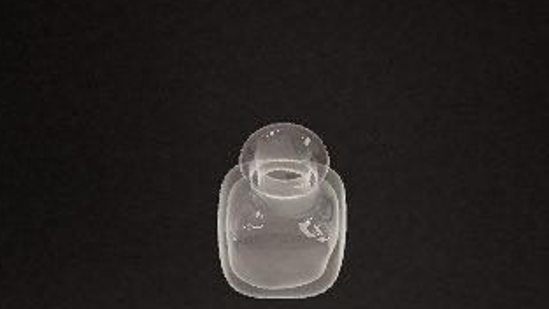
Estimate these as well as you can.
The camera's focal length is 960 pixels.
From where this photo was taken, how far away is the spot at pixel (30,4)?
10.4 cm
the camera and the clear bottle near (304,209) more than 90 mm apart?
yes
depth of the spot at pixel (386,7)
10.3 cm
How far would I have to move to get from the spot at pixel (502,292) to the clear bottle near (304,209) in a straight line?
5.2 cm
